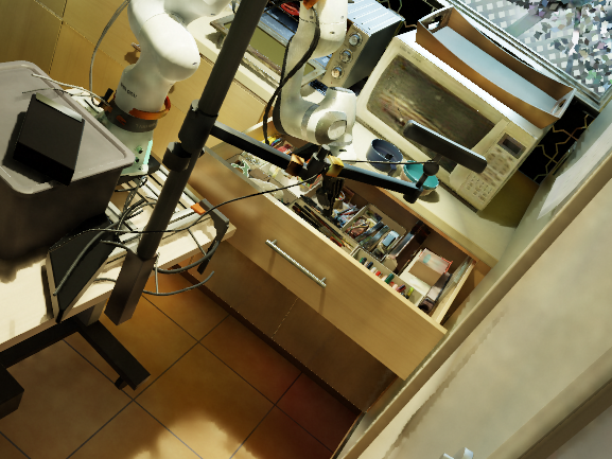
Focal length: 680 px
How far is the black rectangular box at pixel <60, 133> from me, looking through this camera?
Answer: It's about 4.4 ft away.
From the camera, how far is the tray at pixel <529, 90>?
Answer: The camera is 7.1 ft from the tray at pixel <529, 90>.
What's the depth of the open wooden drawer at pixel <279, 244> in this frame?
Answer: Depth: 5.9 ft.
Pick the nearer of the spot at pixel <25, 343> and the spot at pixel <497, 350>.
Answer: The spot at pixel <497, 350>, by the look of it.
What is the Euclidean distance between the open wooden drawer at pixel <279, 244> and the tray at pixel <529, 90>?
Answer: Looks like 3.3 ft.
